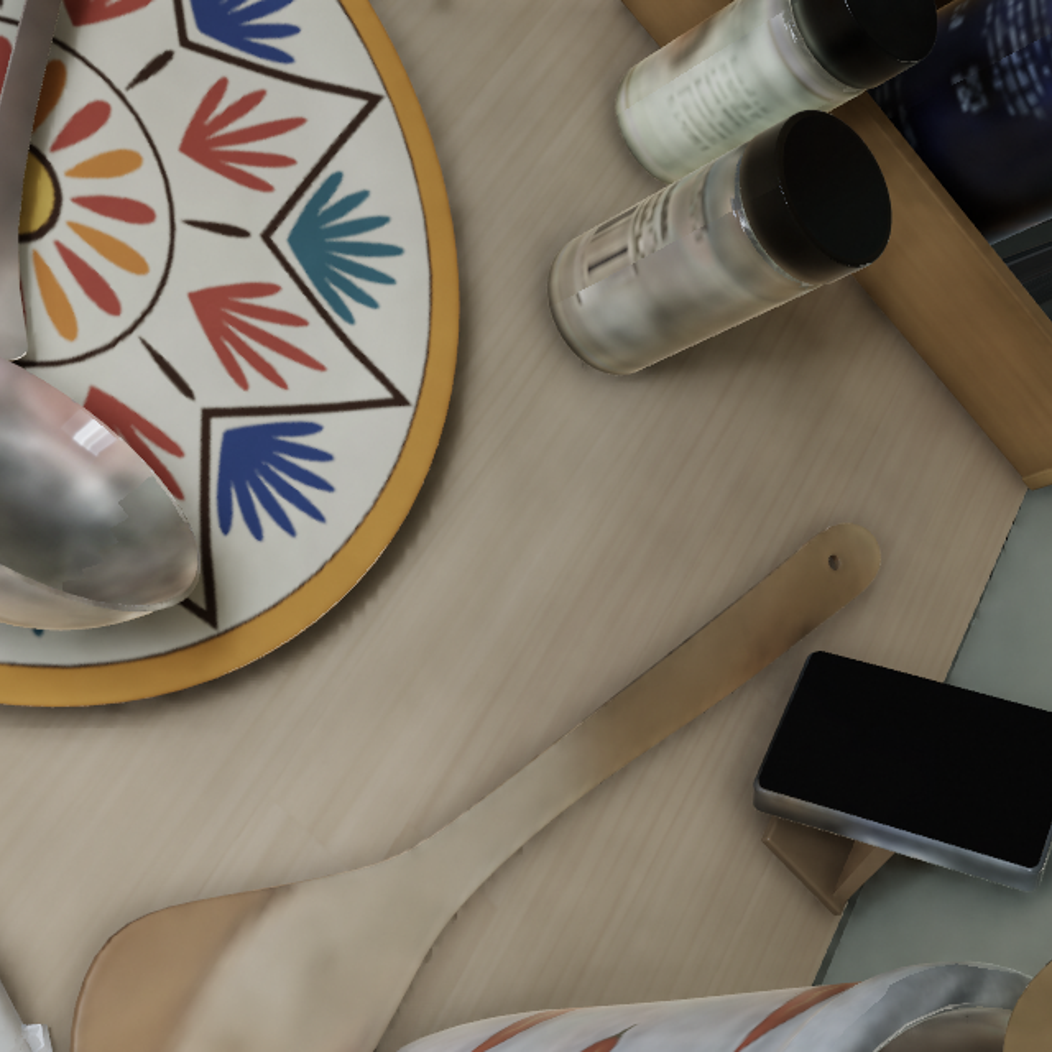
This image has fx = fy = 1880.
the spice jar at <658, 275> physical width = 5 centimetres
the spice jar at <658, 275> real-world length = 11 centimetres
